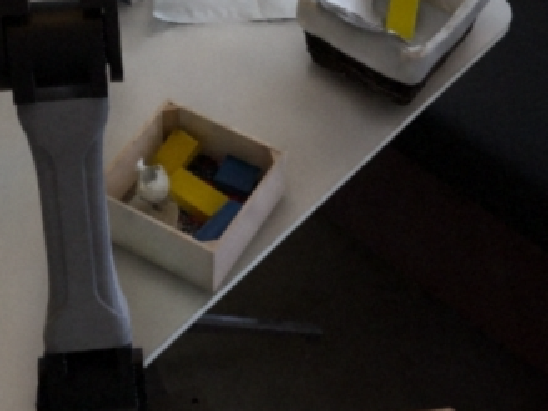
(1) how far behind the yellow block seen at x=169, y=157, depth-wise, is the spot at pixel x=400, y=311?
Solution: 0.79 meters.
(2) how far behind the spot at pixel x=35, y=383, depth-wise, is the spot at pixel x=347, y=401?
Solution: 0.81 meters.
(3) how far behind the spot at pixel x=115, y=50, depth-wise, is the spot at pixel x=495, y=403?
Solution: 0.99 meters.
